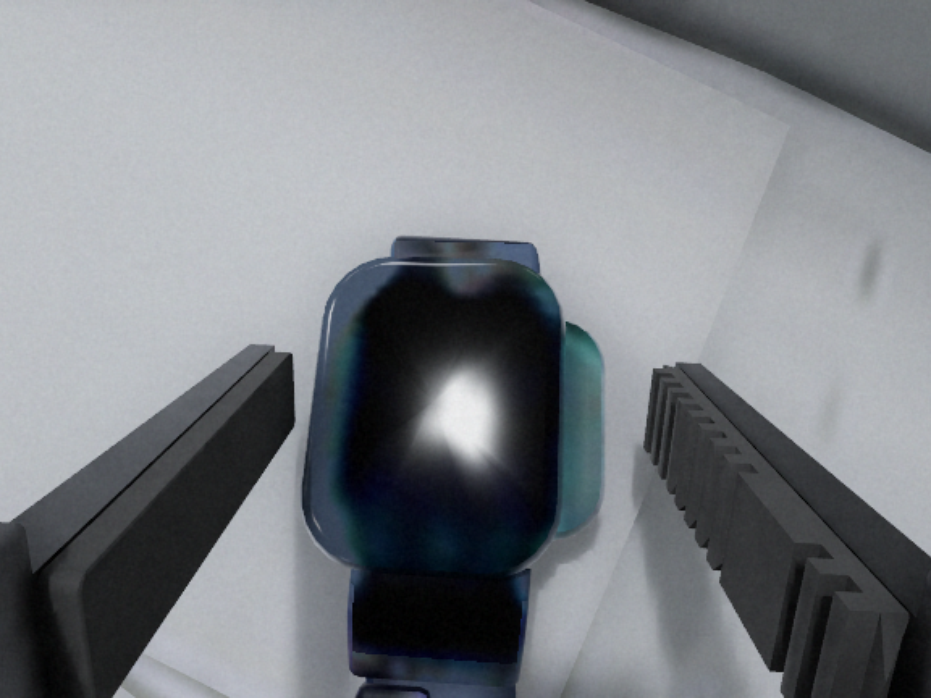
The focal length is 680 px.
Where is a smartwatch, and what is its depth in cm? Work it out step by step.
Position in the image: (438, 340)
Endpoints: (302, 466), (605, 466)
Size in pixels = 605 − 302 = 303 px
True size ≈ 4.4 cm
Distance from the camera = focal length × true size / size in pixels = 680 × 4.4 / 303 = 9.9 cm
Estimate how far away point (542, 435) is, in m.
0.095
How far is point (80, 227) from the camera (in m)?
0.130
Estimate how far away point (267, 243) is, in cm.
12.9
